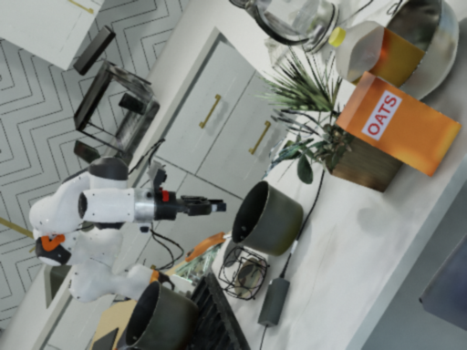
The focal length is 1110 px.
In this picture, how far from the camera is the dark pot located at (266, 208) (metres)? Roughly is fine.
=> 2.6 m
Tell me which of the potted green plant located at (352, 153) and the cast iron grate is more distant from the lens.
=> the cast iron grate
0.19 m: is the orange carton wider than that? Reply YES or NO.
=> NO
